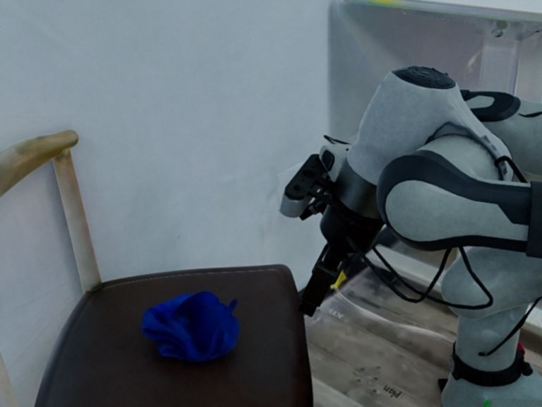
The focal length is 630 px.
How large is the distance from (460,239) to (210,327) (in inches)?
14.32

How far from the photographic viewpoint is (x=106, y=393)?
0.804 metres

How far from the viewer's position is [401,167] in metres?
0.616

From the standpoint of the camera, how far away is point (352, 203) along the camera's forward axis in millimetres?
754

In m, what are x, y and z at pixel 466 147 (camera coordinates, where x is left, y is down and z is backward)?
(-0.199, -0.057, -0.645)

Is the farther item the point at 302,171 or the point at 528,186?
the point at 302,171

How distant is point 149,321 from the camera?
0.828m

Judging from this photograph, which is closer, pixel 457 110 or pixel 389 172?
pixel 389 172

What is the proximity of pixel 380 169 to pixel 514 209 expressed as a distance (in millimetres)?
187

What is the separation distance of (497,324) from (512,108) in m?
0.412

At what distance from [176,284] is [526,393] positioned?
0.704m

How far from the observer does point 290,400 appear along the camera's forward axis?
0.779 metres

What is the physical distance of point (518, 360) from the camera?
1.201 m

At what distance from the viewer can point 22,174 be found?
0.853 meters

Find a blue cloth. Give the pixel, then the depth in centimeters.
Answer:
[181,326], 85.2 centimeters

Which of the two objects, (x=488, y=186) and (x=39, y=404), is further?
(x=39, y=404)

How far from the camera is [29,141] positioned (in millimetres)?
857

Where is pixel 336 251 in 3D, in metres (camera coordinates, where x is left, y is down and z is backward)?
(-0.083, 0.061, -0.799)
